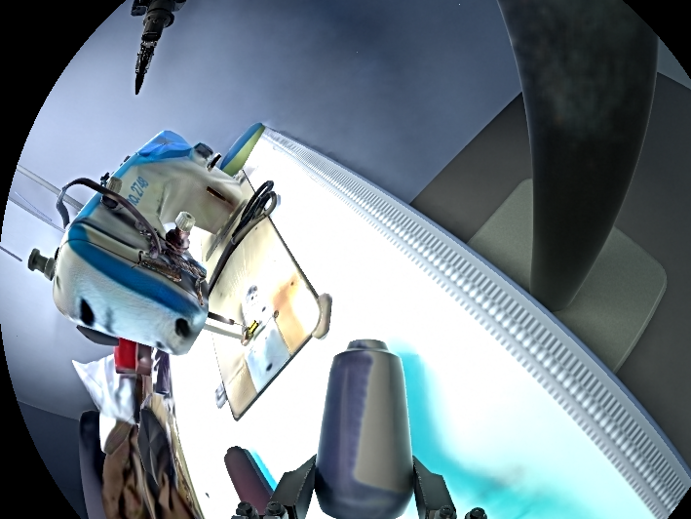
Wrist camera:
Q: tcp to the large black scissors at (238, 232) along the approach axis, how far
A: ~0.216 metres
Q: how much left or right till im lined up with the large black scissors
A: 0.210 metres to the left
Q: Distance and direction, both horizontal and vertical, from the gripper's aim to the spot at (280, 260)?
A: 0.106 metres to the left, then 0.147 metres up
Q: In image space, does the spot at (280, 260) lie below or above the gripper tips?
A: above
